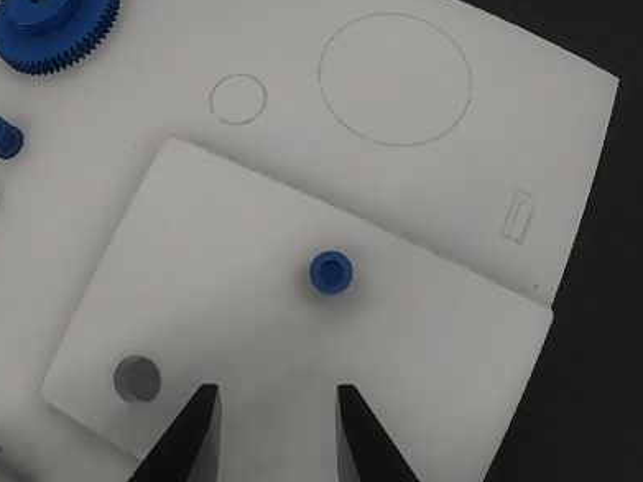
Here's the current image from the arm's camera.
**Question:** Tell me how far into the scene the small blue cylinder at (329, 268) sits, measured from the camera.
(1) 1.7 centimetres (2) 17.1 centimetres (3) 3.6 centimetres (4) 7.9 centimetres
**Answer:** (2)

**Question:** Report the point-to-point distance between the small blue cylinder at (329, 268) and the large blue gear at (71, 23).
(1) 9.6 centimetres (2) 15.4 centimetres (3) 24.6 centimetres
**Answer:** (2)

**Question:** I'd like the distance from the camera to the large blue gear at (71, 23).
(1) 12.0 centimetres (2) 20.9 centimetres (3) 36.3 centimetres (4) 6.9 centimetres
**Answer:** (2)

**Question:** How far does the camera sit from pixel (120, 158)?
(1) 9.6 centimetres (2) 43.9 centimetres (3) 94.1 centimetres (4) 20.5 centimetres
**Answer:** (4)

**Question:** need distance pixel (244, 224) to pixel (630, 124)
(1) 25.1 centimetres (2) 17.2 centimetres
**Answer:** (2)

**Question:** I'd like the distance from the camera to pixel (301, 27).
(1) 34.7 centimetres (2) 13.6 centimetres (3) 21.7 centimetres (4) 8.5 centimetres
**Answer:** (3)

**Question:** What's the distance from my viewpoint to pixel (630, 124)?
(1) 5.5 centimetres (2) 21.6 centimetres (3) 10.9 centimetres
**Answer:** (2)

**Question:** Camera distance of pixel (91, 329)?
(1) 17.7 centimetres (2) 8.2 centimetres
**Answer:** (1)

